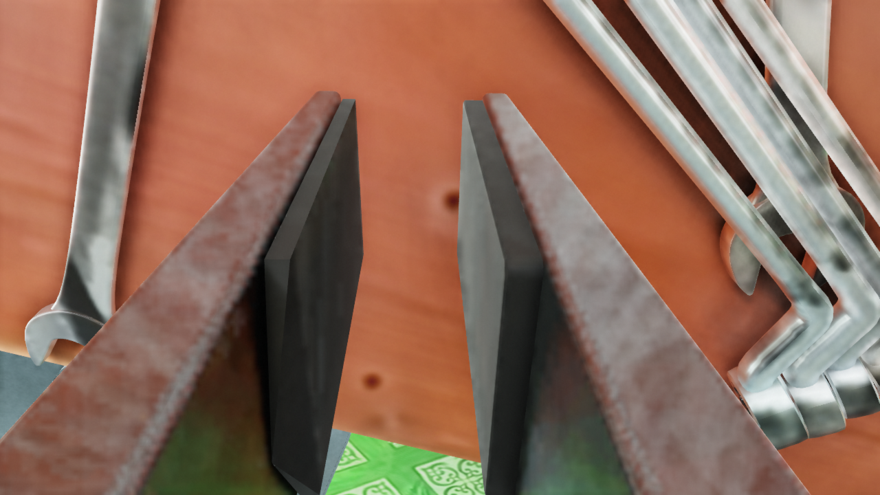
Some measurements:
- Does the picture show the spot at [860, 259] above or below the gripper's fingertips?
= Below.
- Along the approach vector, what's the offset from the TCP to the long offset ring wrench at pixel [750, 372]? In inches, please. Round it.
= 1
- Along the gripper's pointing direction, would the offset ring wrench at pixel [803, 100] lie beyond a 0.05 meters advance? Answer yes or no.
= No.
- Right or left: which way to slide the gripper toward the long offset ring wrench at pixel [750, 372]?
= right
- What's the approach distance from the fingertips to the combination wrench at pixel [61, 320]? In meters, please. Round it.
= 0.03
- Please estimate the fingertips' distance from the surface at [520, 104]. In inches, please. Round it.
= 2
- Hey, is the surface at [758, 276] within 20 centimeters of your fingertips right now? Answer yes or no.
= Yes.
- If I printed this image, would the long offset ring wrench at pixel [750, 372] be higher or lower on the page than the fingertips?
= Lower.
